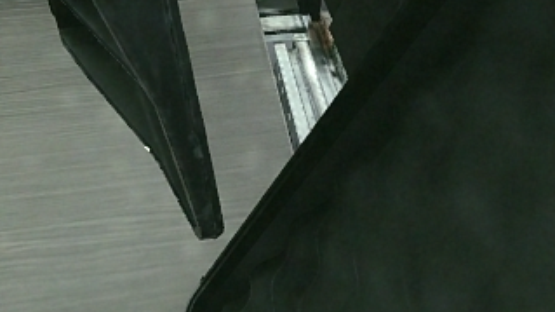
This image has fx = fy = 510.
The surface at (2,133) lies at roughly 347 mm from the camera.
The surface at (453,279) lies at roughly 107 mm from the camera.
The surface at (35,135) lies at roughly 346 mm from the camera.
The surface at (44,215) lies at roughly 303 mm from the camera.
